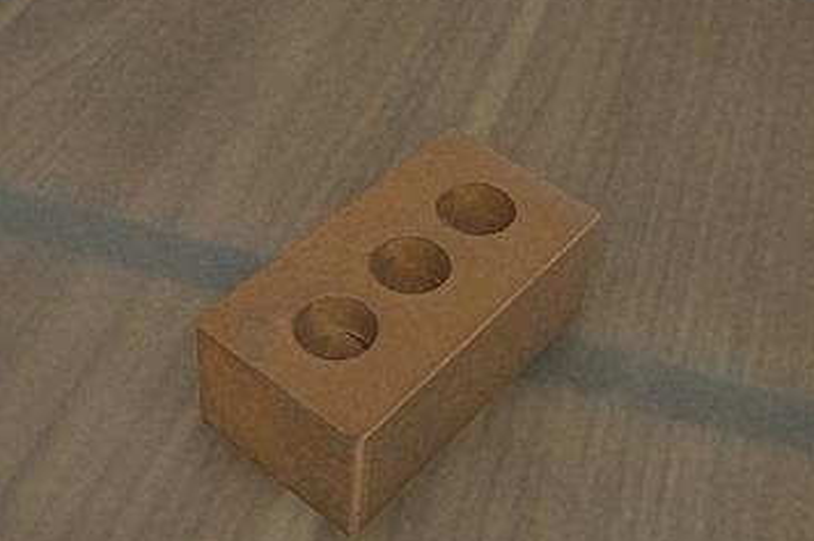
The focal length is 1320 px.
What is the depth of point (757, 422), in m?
0.361
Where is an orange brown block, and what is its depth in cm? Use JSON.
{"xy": [315, 381], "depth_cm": 30.9}
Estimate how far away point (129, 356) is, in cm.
35.8
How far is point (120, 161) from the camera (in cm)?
41.6
